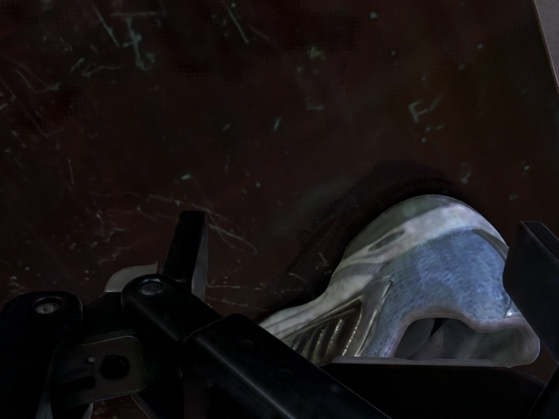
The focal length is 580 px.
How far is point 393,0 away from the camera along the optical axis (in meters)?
0.31

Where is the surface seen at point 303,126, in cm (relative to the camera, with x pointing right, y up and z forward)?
(1.4, 4.8, 33.4)

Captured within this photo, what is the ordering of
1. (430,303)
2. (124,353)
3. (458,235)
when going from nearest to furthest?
(124,353), (430,303), (458,235)

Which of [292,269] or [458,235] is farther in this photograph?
[292,269]

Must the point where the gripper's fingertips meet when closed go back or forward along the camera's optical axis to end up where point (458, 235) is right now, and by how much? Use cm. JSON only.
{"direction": "forward", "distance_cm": 14.2}

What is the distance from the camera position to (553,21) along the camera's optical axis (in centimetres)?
108.7

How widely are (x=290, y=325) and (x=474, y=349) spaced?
0.11 meters

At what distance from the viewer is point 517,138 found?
345 millimetres

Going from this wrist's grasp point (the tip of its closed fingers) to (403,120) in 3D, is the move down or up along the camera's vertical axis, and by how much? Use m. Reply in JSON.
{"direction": "up", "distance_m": 0.059}

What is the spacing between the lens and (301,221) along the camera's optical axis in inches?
14.16

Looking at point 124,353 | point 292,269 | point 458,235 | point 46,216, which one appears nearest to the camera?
point 124,353

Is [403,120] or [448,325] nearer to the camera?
[403,120]

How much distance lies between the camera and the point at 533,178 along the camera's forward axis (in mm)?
356

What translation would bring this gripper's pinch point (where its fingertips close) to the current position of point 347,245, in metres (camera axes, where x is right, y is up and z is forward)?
(0.022, -0.016, 0.191)

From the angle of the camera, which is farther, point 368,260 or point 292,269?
point 292,269

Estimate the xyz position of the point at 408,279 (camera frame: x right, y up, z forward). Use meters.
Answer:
(0.068, -0.037, 0.305)

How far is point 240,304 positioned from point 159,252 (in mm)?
65

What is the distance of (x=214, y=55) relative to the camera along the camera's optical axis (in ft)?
1.03

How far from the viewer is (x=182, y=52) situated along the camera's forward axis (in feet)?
1.02

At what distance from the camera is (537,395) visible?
0.317 feet

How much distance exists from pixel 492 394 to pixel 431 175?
0.875 feet

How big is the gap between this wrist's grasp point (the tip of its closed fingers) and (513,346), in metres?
0.17

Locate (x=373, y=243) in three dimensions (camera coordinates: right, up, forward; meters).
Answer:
(0.056, -0.020, 0.345)

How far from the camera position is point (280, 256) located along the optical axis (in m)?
0.37

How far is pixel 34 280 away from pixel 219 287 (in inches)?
4.57

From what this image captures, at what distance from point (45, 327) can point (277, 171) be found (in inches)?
9.77

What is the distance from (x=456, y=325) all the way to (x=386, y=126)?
131 millimetres
